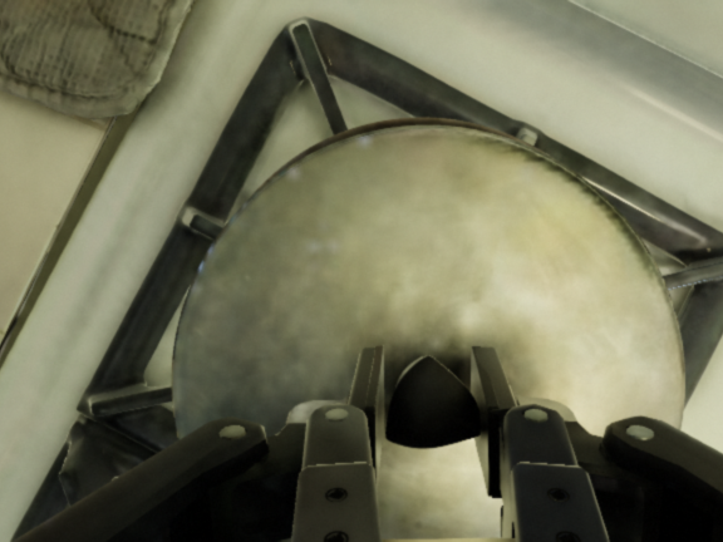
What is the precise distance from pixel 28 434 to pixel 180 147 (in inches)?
6.36

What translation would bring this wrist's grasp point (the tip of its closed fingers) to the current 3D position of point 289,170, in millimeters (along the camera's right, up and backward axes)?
(-41, 62, -21)

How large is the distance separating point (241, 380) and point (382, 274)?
5.2cm

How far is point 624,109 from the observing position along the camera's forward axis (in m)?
0.277

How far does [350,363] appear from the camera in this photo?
162mm

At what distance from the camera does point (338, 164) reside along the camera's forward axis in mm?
172

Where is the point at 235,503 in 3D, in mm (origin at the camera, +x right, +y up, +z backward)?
(-22, -41, -104)

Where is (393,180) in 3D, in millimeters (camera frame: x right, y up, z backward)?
(10, 27, -168)

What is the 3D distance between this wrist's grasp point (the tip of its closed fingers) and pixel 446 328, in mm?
16

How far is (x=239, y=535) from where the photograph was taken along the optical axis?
106 mm

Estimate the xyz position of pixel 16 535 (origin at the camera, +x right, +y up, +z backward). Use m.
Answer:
(-0.168, -0.130, -0.296)

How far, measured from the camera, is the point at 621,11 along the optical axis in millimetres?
158

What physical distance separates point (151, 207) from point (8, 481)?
0.503ft

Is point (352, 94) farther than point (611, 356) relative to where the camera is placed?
Yes

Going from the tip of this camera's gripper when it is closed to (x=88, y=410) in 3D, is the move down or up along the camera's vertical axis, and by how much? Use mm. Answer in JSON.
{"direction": "down", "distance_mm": 37}

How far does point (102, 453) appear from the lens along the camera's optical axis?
0.952 feet

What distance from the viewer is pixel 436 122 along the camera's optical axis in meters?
0.202

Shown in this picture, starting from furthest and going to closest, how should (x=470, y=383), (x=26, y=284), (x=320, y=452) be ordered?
(x=26, y=284), (x=470, y=383), (x=320, y=452)

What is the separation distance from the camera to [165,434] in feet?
0.944

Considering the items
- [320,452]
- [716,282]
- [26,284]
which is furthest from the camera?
[26,284]

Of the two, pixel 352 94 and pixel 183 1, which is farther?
pixel 352 94

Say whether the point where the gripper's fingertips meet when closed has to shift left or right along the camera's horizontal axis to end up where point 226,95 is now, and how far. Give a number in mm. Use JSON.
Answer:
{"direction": "left", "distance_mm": 86}

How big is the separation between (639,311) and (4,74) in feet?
0.964

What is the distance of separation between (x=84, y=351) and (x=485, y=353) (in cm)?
22.8

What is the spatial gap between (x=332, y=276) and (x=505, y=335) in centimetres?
5.2

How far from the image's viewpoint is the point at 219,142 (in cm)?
28.7

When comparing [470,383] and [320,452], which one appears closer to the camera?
[320,452]
